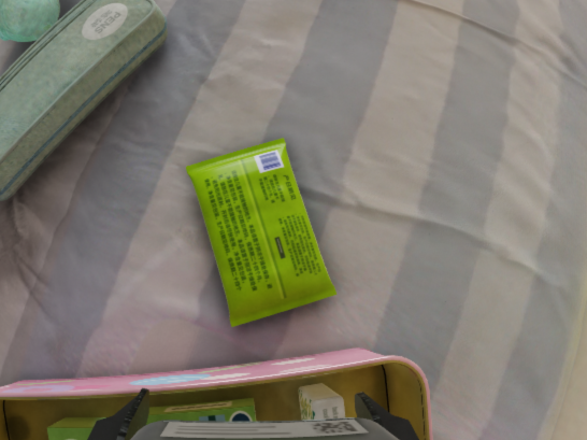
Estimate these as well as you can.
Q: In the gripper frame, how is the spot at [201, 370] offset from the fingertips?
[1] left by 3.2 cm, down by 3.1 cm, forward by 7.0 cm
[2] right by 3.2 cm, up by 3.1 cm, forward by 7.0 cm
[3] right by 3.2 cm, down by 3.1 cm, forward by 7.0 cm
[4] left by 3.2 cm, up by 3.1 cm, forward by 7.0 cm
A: 1
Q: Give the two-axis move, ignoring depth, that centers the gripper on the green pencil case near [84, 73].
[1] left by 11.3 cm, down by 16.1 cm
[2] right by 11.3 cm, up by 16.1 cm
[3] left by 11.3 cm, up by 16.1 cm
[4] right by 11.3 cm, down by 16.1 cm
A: 3
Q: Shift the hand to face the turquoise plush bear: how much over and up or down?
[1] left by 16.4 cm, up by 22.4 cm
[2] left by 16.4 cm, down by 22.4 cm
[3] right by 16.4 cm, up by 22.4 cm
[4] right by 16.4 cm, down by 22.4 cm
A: 1
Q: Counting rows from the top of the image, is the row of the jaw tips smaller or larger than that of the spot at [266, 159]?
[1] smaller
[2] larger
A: 2
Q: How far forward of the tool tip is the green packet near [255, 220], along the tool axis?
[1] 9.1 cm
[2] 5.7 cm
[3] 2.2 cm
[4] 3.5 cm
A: 1
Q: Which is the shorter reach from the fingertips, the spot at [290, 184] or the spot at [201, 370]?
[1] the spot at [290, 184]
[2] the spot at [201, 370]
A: 2
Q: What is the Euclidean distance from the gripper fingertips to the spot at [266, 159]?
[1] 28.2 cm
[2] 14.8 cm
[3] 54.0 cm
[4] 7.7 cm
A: 2
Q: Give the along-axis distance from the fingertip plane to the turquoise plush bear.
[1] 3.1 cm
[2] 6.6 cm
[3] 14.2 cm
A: 3
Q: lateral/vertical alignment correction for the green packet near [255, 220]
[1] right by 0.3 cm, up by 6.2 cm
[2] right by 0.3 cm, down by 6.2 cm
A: 1
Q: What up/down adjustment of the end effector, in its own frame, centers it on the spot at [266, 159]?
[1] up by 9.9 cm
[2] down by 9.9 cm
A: 1
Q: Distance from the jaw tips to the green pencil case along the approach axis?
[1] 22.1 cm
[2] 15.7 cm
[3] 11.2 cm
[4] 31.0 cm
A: 3
